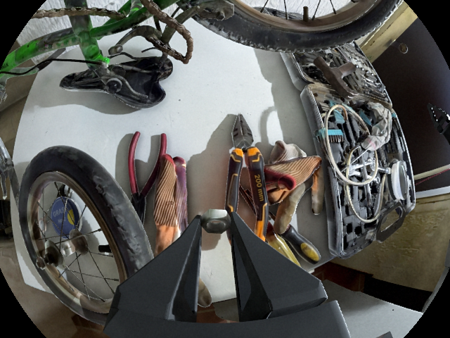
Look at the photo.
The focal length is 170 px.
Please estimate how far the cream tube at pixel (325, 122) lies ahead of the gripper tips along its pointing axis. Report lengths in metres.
0.162 m along the approach axis.
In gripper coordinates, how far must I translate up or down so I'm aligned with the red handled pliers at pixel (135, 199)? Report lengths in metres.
Move 0.058 m down.
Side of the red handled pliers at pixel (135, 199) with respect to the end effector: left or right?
I'd say left.
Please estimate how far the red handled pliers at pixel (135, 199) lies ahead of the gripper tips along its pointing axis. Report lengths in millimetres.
Roughly 99 mm.
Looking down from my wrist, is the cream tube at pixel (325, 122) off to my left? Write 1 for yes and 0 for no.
0
